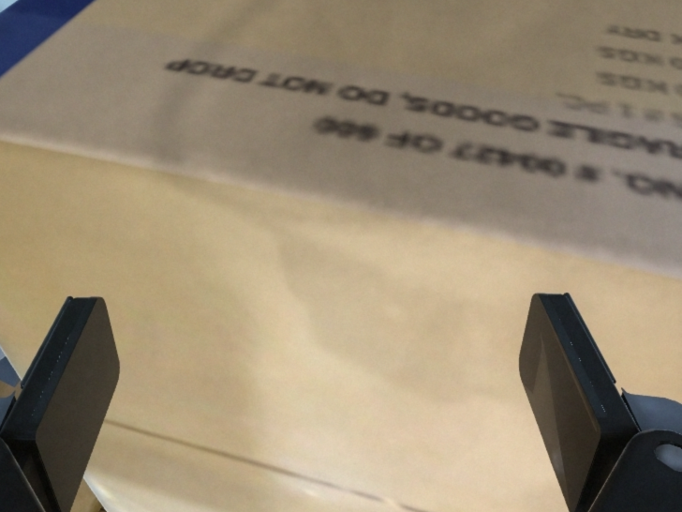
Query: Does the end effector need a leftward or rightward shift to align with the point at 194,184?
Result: left
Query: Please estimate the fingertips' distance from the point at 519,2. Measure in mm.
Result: 173 mm
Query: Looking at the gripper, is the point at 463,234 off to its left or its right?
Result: right
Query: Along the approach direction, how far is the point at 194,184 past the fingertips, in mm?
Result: 46 mm
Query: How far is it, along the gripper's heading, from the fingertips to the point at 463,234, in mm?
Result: 25 mm
